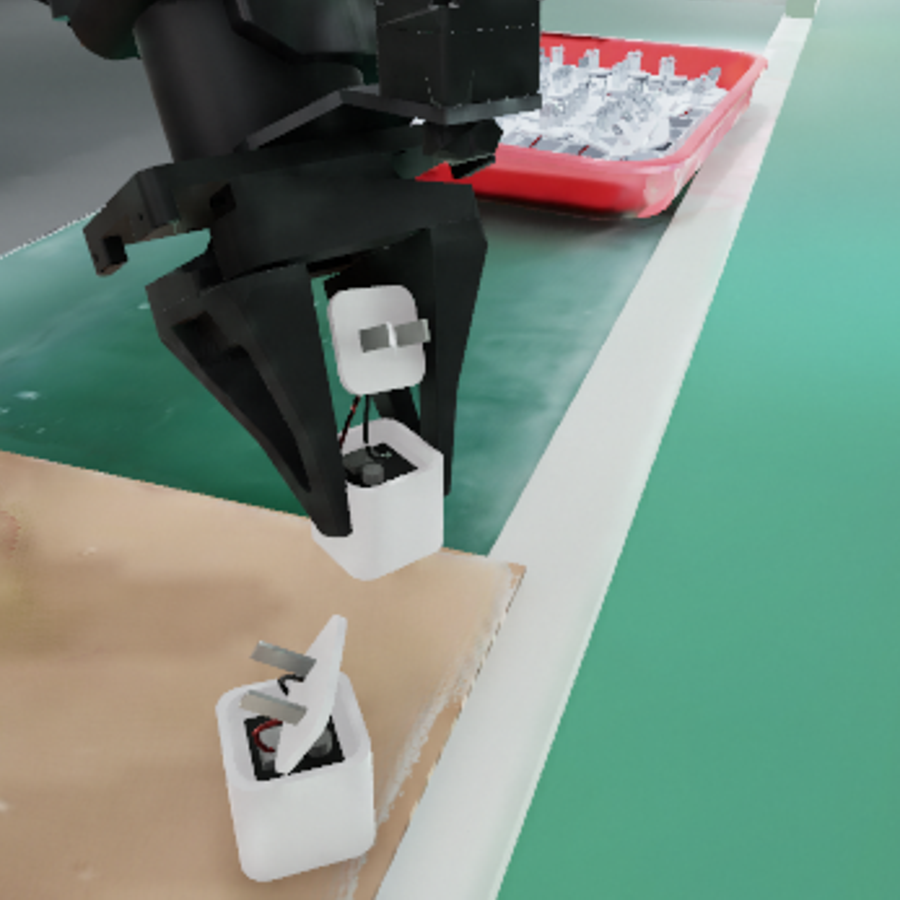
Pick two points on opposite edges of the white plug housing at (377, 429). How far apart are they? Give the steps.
Real size ≈ 8.1 cm
Edge pixels: (377, 287), (377, 577)
Apparent size = 577 − 287 = 290 px
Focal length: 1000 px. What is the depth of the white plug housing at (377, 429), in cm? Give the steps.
Distance = focal length × real size / apparent size = 1000 × 8.1 / 290 = 27.9 cm
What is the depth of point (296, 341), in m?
0.25
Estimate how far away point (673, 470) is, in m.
0.41
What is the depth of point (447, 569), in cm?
32.8
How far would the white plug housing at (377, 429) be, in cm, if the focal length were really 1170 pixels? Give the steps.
Distance = focal length × real size / apparent size = 1170 × 8.1 / 290 = 32.7 cm
